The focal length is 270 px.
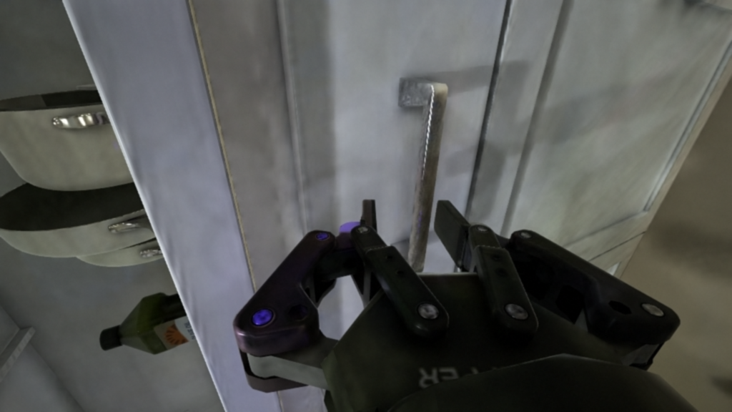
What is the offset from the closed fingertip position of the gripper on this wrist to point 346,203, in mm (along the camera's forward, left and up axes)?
(19, 40, 5)

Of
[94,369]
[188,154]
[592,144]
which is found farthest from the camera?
[94,369]

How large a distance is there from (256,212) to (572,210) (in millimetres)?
434

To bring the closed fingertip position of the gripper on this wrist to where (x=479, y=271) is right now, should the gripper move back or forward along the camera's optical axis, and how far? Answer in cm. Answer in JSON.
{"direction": "back", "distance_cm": 7.5}

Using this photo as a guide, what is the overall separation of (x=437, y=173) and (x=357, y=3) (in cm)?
13.2

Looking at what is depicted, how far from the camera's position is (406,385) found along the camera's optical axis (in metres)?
0.064

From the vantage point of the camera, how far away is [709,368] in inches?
24.64

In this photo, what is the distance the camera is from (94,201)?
0.548 m

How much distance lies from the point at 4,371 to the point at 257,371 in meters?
0.959

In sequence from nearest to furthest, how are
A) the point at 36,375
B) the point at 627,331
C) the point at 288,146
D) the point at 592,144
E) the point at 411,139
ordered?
the point at 627,331, the point at 288,146, the point at 411,139, the point at 592,144, the point at 36,375

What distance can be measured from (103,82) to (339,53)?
0.349 ft

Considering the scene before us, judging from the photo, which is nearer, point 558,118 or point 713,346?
point 558,118

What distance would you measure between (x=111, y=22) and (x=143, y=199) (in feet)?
0.223

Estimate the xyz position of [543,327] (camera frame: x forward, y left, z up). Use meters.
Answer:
(0.081, -0.054, -0.037)

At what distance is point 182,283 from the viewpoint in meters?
0.144

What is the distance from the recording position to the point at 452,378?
66mm

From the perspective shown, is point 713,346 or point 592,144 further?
point 713,346

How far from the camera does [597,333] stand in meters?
0.088

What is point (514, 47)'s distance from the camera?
0.210m

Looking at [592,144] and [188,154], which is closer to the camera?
[188,154]

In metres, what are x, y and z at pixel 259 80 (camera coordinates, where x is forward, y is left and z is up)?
(0.157, 0.062, 0.073)

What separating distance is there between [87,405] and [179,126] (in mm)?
1233

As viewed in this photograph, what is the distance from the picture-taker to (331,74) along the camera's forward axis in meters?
0.155

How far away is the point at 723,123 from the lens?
541mm

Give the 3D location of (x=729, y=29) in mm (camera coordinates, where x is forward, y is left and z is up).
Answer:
(394, -536, 260)

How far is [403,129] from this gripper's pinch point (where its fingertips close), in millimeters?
61

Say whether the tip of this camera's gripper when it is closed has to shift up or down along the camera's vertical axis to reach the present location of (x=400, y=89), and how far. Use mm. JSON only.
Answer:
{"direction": "up", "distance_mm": 80}
